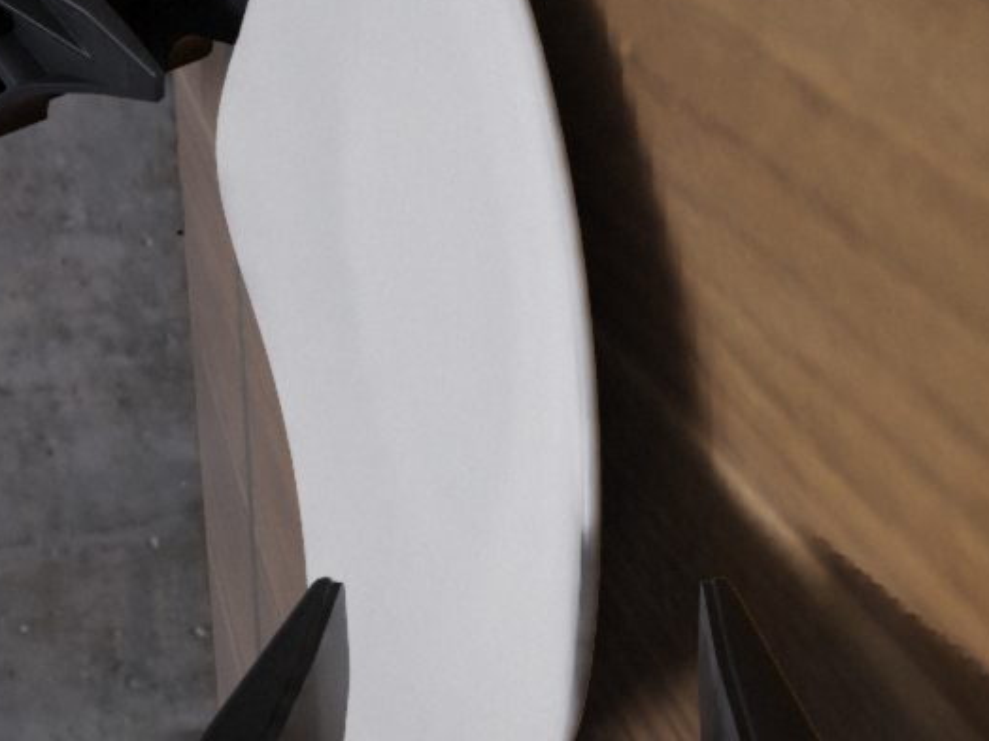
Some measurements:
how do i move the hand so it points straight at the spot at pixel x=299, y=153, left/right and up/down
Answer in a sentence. 2.7 inches to the left and 0.3 inches up should do it.
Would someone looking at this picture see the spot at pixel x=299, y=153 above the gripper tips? Yes.
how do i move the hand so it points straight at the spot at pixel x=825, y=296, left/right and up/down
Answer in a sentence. 1.2 inches to the right and 1.3 inches up should do it.
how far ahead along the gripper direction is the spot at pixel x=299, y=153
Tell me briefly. Estimated 8.3 inches.
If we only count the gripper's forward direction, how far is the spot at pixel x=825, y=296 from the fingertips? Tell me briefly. 0.4 inches in the pointing direction.
